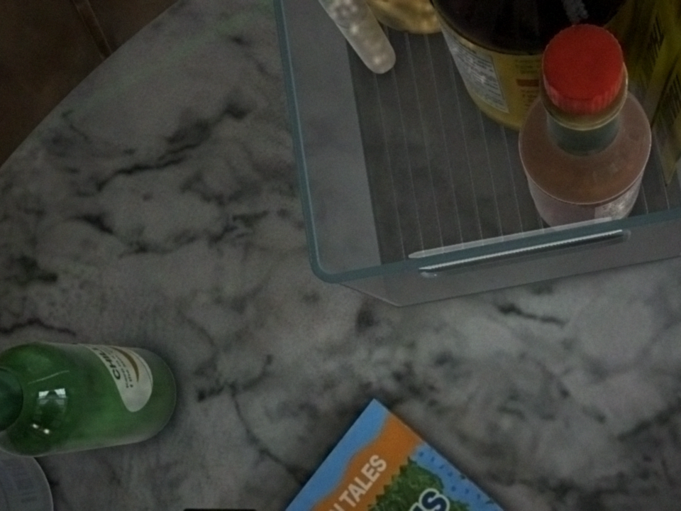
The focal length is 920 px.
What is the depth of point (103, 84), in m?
0.508
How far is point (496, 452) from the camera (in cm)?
43.7
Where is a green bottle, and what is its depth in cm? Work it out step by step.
Pixel: (54, 411)
Endpoints: (53, 342), (53, 454)
Apparent span = 454 - 342 = 112 px
True span ≈ 4.6 cm
Depth = focal length * true span / apparent span = 920 * 4.6 / 112 = 37.8 cm
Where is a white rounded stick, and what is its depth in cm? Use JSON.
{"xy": [381, 57], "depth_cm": 45.0}
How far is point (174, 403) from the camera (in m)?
0.472
